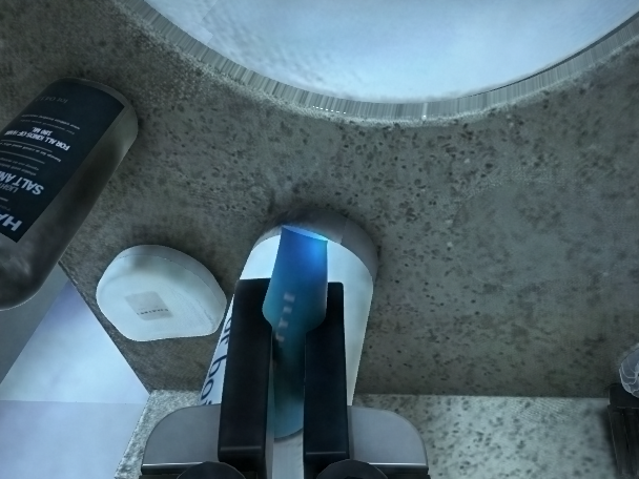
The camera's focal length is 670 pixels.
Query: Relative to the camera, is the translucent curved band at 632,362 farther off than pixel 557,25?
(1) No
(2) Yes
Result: 2
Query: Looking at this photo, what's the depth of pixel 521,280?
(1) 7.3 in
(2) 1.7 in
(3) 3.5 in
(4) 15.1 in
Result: 4
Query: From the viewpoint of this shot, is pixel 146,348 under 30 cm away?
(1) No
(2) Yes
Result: 1
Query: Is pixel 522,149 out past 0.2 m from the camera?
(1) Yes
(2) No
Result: 1
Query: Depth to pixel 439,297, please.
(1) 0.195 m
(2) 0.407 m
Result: 2
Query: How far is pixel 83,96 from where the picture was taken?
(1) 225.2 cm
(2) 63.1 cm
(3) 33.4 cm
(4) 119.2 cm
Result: 3
